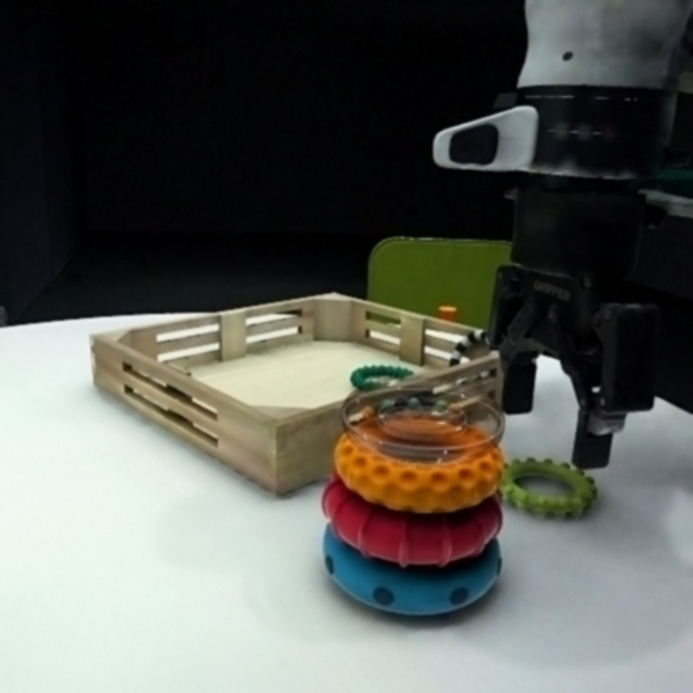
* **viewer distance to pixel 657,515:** 45.6 cm
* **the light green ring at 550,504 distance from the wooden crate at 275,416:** 18.5 cm
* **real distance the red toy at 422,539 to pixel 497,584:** 7.5 cm
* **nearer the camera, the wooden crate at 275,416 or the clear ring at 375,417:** the clear ring
